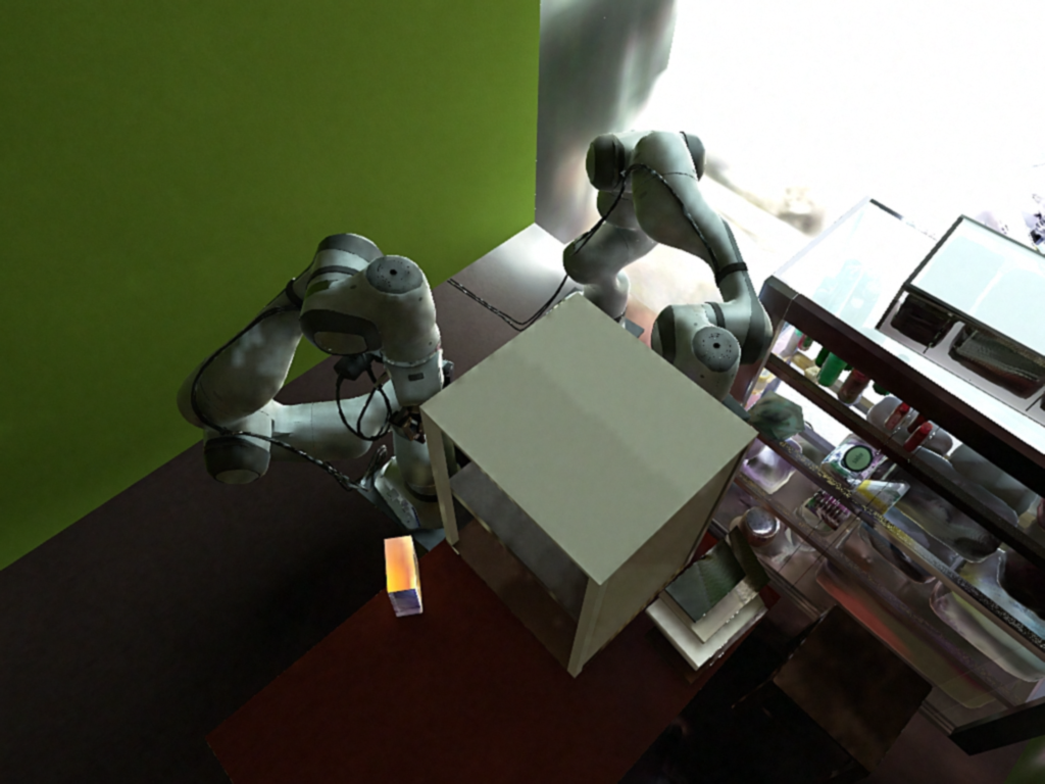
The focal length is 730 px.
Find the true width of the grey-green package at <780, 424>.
about 118 millimeters

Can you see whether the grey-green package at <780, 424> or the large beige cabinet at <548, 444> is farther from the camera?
the grey-green package

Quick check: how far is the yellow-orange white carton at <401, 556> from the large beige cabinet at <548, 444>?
about 410 millimeters

